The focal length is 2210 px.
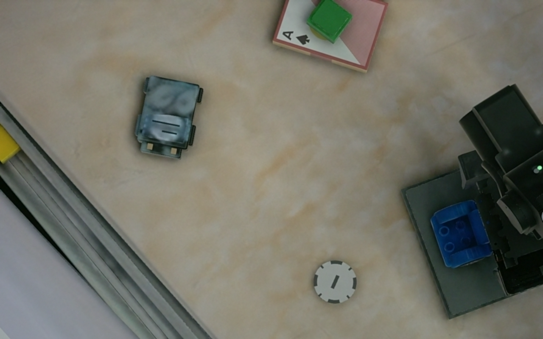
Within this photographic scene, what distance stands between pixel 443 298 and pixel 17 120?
430 mm

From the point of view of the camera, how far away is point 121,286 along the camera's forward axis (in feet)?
6.825

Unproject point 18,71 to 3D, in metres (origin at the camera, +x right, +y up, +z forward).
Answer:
(-0.235, 0.091, 2.050)

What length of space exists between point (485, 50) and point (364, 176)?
0.165 m

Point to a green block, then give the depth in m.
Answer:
(322, 22), 2.014 m

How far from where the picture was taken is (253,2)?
2.060 m

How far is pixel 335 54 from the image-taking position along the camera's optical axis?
2.036 meters

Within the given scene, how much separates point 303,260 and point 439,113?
18.7cm

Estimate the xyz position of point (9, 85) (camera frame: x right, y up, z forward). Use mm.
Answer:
(-243, 78, 2048)

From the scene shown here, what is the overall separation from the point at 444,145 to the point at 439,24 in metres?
0.114

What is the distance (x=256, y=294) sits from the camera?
2.032 meters

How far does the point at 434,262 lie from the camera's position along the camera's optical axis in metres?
2.023

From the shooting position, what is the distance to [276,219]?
6.693ft

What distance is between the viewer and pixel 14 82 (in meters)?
2.049

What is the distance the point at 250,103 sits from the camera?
6.728ft
